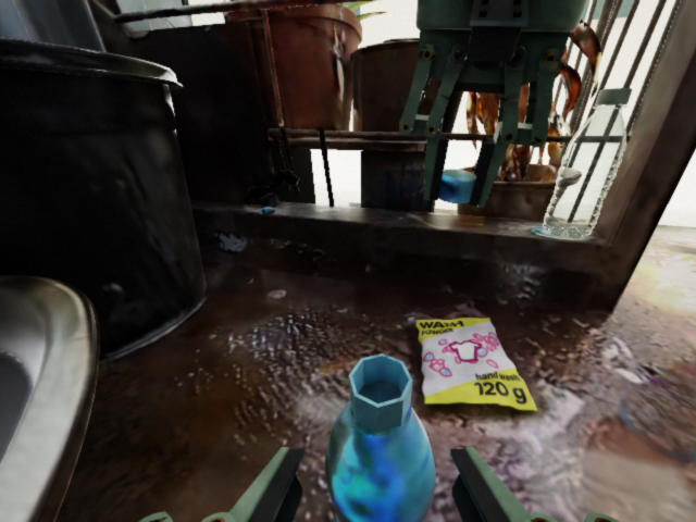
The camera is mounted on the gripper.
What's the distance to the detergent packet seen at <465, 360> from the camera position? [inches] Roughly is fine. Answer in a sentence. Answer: I'd estimate 11 inches.
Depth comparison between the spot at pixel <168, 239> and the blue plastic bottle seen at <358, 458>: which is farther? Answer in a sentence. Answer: The spot at pixel <168, 239> is more distant.
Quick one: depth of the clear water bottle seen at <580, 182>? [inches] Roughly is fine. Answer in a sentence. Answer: The clear water bottle seen at <580, 182> sits about 12 inches away.
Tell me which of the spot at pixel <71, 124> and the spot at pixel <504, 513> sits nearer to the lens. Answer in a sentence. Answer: It looks like the spot at pixel <504, 513> is nearer.
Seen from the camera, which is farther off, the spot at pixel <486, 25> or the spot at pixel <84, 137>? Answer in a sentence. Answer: The spot at pixel <84, 137> is further.
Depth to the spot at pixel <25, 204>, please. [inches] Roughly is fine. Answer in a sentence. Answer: The depth is 10 inches.
